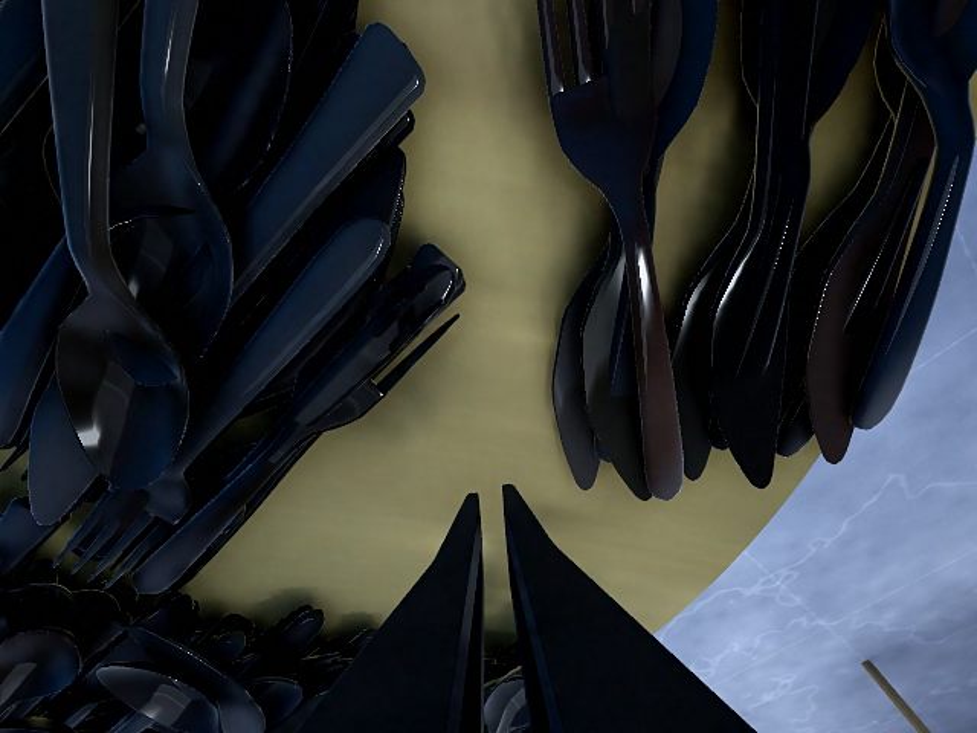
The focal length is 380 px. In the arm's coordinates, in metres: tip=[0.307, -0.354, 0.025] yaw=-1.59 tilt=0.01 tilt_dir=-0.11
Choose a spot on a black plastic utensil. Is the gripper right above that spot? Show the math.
Black plastic utensil: pixel (623, 435)
Spot straight below the gripper: (488, 456)
Gap right in the image: about 0.043 m
Gap up in the image: about 0.012 m
Image right, in the arm's axes = (cos(yaw), sin(yaw)) = (cos(-1.59), sin(-1.59)) = (-0.019, -1.000)
Image up, in the arm's axes = (-sin(yaw), cos(yaw)) = (1.000, -0.019)
Move = gap right * image right + gap up * image up = 0.043 * (-0.019, -1.000) + 0.012 * (1.000, -0.019) = (0.011, -0.043) m
Target = tip + move = (0.307, -0.354) + (0.011, -0.043) = (0.318, -0.397) m
Distance to move = sqrt(0.011^2 + (-0.043)^2) = 0.044 m
Lined up (within 0.02 m)? 0.044 >= 0.02, so no
